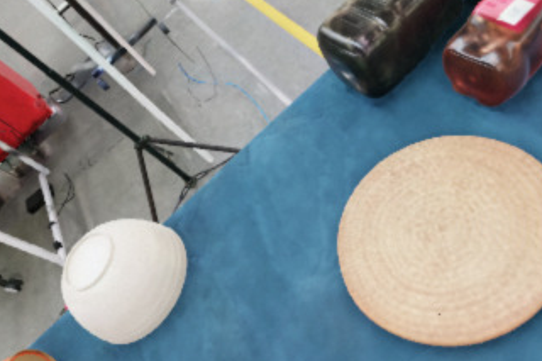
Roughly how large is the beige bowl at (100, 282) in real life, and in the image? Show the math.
Real size ≈ 10.0 cm
Edges: (85, 235), (165, 316)
Size in the image = sqrt((165 - 85)^2 + (316 - 235)^2) = 114 px
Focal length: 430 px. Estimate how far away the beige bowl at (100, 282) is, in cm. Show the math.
Depth = focal length * real size / size in the image = 430 * 10.0 / 114 = 37.7 cm
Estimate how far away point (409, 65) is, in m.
0.36
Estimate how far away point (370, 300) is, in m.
0.29
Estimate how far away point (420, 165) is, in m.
0.32
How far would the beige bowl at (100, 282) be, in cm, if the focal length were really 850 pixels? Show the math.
Depth = focal length * real size / size in the image = 850 * 10.0 / 114 = 74.6 cm
